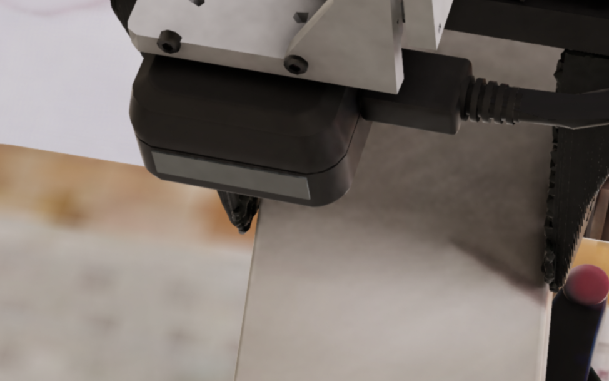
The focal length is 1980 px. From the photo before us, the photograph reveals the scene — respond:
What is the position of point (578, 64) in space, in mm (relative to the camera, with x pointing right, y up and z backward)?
(55, 25, -398)

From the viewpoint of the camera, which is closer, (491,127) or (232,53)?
(232,53)

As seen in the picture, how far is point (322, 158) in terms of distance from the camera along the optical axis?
35.6 centimetres

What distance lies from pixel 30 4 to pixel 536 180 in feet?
1.995

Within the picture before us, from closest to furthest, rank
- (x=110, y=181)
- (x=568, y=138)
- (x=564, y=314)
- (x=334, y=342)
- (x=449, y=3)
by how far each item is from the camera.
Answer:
(x=449, y=3), (x=568, y=138), (x=334, y=342), (x=564, y=314), (x=110, y=181)

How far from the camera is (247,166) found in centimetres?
36.3

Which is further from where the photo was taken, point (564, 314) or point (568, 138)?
point (564, 314)

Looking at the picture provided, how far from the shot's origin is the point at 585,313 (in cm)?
52.3

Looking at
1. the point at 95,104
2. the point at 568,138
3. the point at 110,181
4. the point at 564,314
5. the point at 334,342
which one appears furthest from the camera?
the point at 95,104

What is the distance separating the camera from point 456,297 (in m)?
0.456

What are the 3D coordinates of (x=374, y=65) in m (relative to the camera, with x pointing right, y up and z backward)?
(0.012, 0.022, -0.345)

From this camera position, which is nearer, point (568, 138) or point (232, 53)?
point (232, 53)

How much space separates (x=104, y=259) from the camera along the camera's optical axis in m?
0.563

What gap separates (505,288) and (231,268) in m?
0.122

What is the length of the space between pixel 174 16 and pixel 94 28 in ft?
2.183

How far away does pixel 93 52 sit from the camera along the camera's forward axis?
3.310 feet

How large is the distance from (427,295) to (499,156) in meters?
0.038

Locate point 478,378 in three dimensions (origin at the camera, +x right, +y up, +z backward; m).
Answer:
(0.039, -0.042, -0.447)

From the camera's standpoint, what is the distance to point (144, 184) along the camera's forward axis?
576mm

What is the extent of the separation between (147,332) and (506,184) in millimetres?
130

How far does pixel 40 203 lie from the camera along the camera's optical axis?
22.67 inches

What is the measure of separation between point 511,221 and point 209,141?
0.121 metres

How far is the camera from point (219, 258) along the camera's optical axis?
1.834 feet
